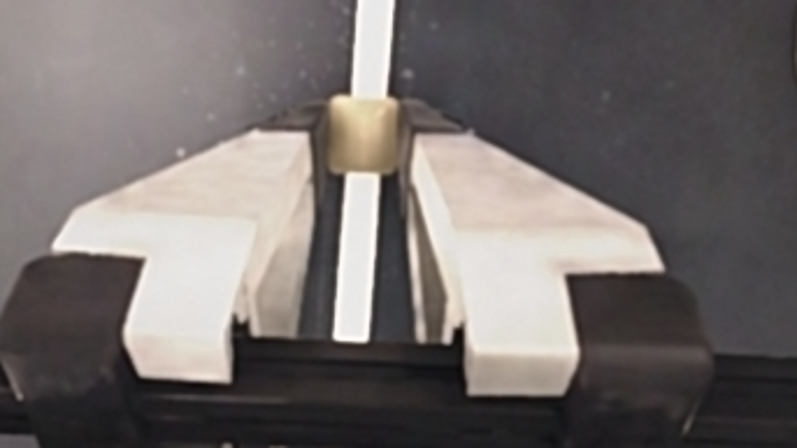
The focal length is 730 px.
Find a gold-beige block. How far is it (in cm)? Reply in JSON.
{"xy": [356, 152], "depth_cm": 16.0}
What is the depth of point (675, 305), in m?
0.081
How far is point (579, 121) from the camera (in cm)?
19.7
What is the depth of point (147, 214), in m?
0.093
